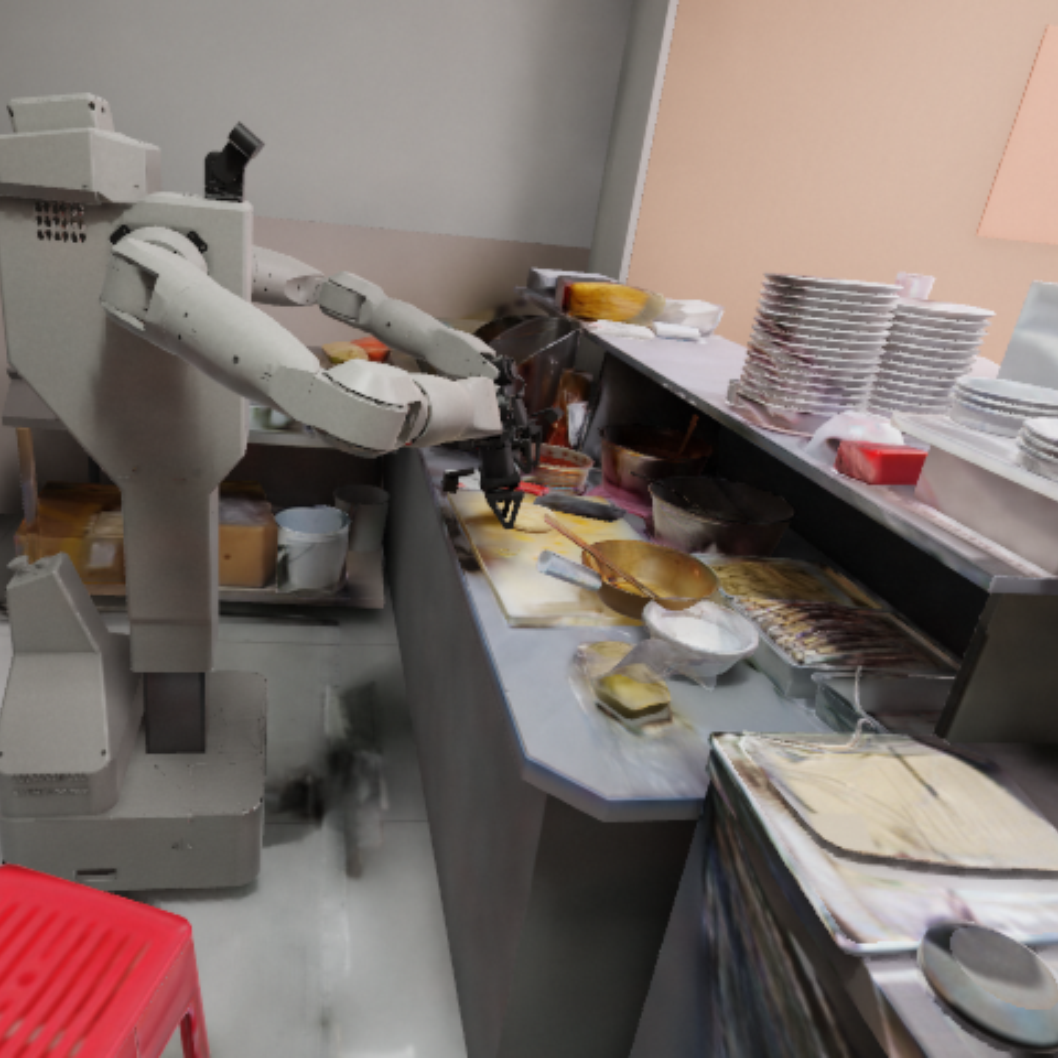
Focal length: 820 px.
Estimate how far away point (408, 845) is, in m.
1.89
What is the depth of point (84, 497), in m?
2.83
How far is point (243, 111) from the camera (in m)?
2.85
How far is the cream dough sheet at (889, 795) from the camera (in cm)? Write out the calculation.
Actual span: about 26.2 cm
Opposite edges: (769, 779), (1044, 816)
Span in the image = sqrt((1044 - 769)^2 + (816 - 779)^2) = 277 px
Depth = focal length * actual span / span in the image = 820 * 26.2 / 277 = 77.6 cm
